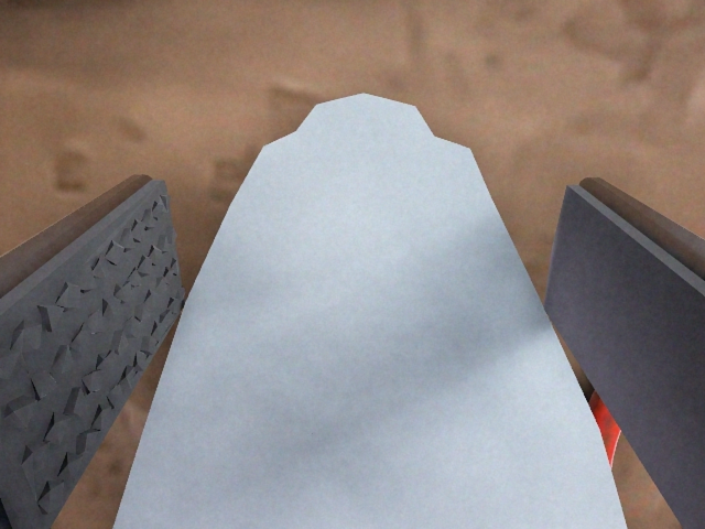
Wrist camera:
distance camera the spot at pixel <491, 46>
(Unit: millimetres) Digits only.
Answer:
115
How far away does the spot at pixel <198, 423> sit from the point where this was shot? (Unit: millimetres) Digits only.
Answer:
101
What's the straight distance from the spot at pixel <491, 46> over to the spot at pixel <657, 95>? (Unit: millimetres) Digits only.
Answer:
40
